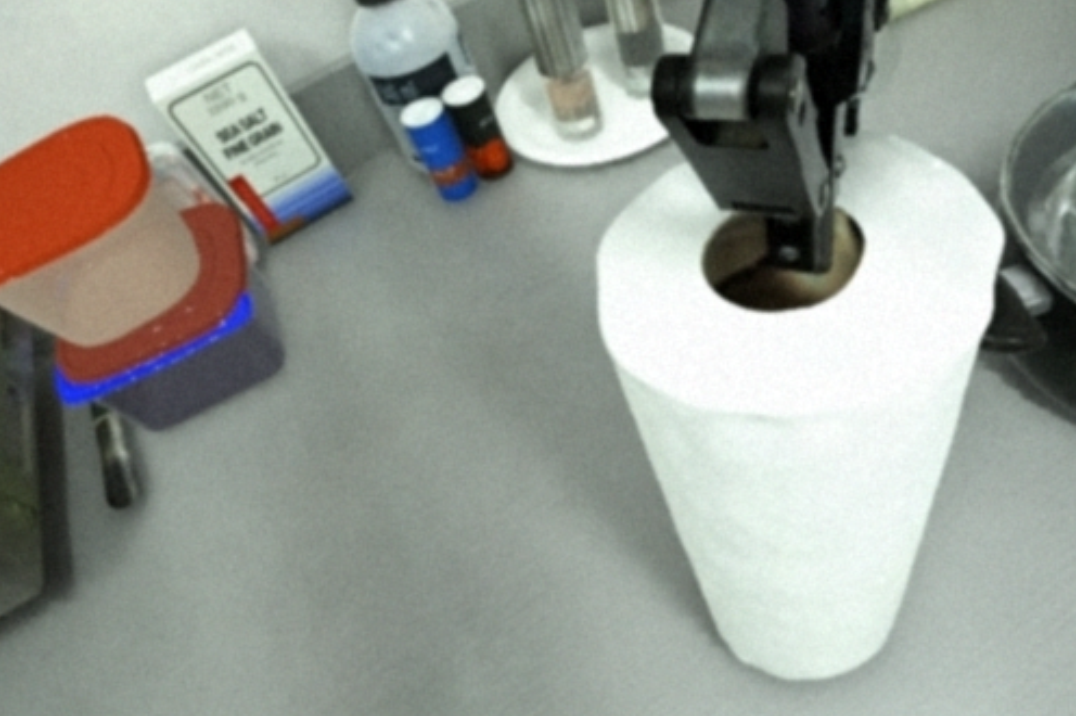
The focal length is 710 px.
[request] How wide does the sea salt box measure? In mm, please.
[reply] Around 97 mm, I'd say.
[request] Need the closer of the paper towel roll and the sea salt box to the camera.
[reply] The paper towel roll.
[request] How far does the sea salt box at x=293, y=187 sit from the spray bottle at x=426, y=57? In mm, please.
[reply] 190 mm
